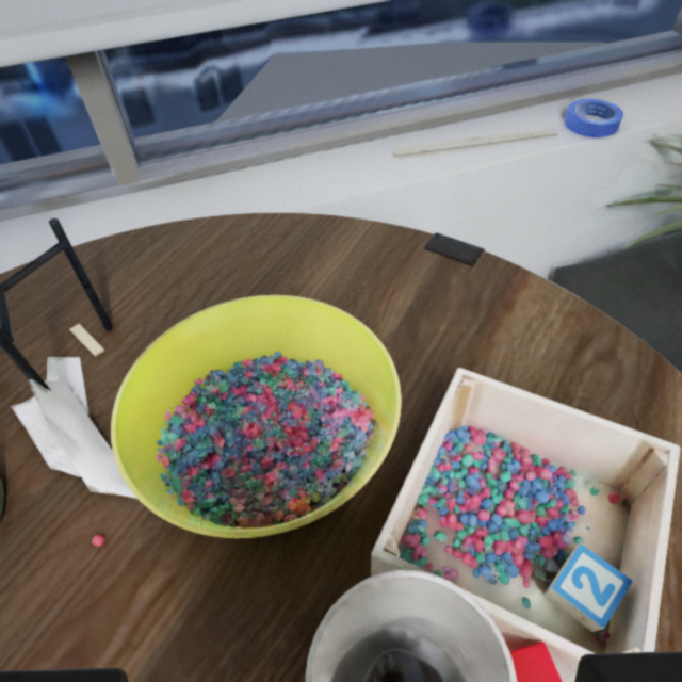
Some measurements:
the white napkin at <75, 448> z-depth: 362 mm
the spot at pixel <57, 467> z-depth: 380 mm
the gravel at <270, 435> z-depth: 364 mm
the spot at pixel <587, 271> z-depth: 1164 mm
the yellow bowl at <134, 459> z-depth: 324 mm
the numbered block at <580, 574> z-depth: 289 mm
